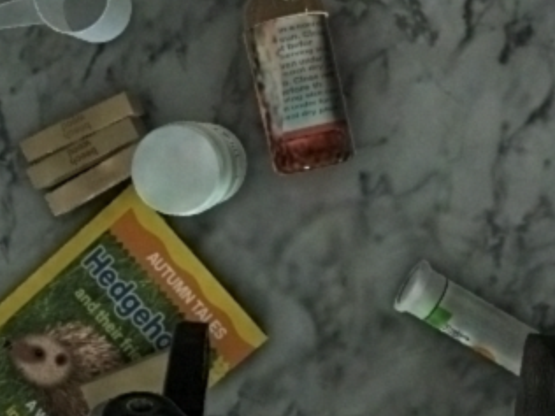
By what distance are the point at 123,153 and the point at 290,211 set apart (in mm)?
110

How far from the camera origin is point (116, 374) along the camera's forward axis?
48.4 cm

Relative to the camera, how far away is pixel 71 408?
506mm

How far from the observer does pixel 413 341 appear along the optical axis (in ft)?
1.612

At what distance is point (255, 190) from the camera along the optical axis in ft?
1.613

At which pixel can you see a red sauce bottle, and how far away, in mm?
(301, 14), 433 mm

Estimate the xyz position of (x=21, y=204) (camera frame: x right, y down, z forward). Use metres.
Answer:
(-0.169, -0.002, 0.506)

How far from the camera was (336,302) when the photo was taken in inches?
19.43

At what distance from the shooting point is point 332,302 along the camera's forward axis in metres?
0.494

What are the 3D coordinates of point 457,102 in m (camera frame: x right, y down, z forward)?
(0.109, -0.064, 0.476)

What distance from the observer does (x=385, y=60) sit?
478mm

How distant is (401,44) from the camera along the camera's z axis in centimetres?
47.6
